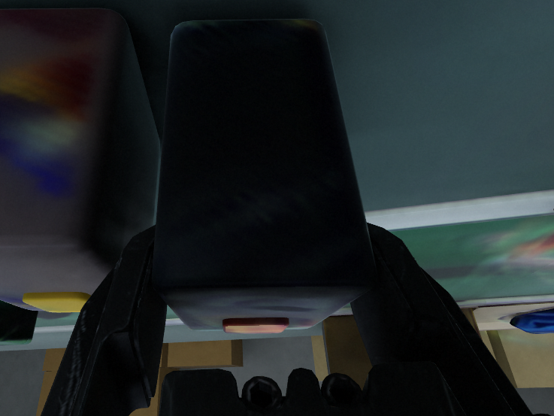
Distance from camera to the spot at [375, 59]: does it exceed 13 inches? -> no
From the camera, how far is the spot at [510, 105], in inches? Tell me briefly. -> The spot at [510, 105] is at a depth of 7.9 inches.
How far does the spot at [63, 153] lie from the point of view of this shot, in inches? Tell me briefly. -> The camera depth at the spot at [63, 153] is 3.5 inches.
How distant is the spot at [510, 105] from the spot at [63, 153], in inches? Answer in a sentence. -> The spot at [63, 153] and the spot at [510, 105] are 8.3 inches apart.
